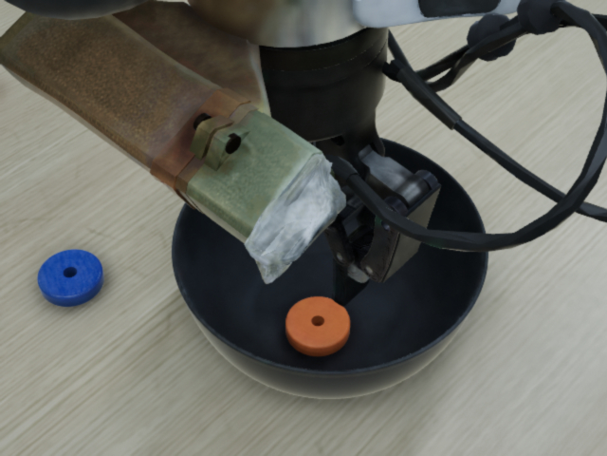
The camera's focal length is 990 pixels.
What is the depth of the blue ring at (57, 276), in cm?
55.5
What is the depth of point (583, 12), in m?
0.292
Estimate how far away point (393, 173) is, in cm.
41.8
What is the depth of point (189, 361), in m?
0.561
